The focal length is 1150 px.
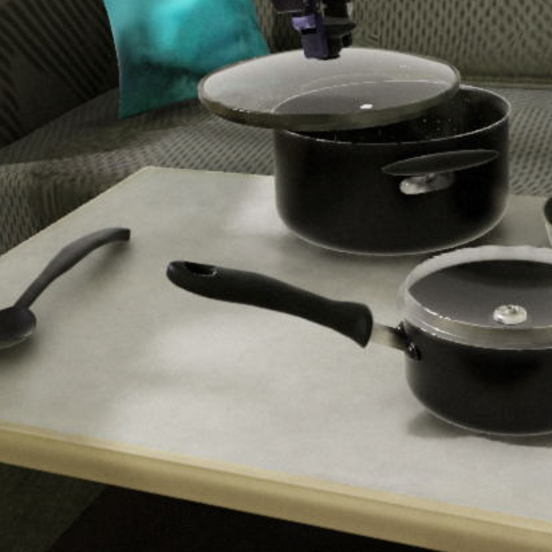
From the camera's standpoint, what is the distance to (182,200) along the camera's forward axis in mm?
1219

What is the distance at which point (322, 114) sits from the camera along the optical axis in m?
0.925

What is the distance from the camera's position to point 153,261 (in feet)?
3.487

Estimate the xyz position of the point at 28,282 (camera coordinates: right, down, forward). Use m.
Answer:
(-0.222, 0.005, 1.035)

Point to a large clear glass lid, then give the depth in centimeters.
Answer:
(382,86), 96.0 centimeters

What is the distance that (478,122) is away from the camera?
114.6 cm

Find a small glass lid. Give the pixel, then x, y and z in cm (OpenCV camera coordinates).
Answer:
[528, 300], at (17.5, 1.7, 80.2)

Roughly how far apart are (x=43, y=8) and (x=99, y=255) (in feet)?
2.447

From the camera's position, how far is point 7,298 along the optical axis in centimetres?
100.4

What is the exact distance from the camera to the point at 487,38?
1.737 meters

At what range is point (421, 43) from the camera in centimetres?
177.4

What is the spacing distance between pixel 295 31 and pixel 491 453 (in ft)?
4.028

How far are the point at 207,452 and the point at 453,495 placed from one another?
0.163 m

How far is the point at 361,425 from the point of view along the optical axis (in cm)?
77.3

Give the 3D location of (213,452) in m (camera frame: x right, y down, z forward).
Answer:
(-0.041, 0.115, 0.752)

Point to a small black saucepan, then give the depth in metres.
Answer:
[469, 381], 0.731 metres
